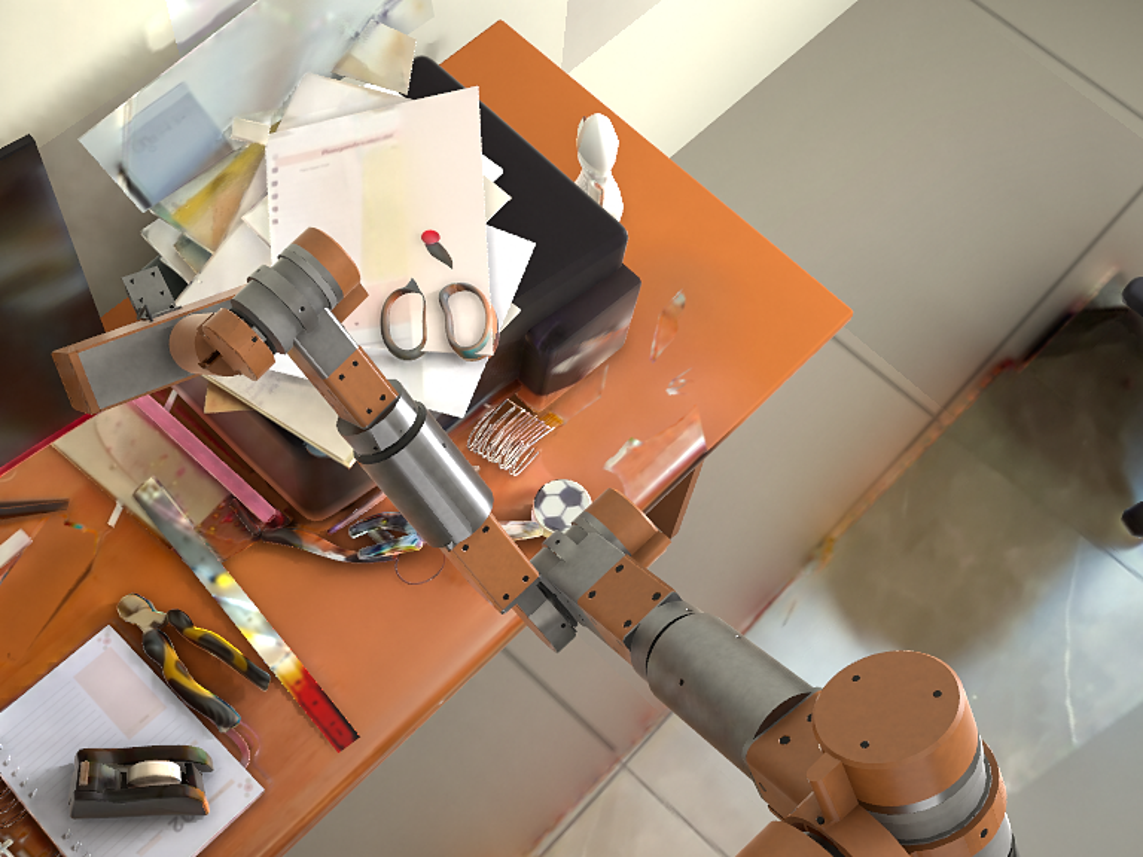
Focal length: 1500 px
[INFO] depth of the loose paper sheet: 1.3 m
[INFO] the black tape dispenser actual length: 0.1 m
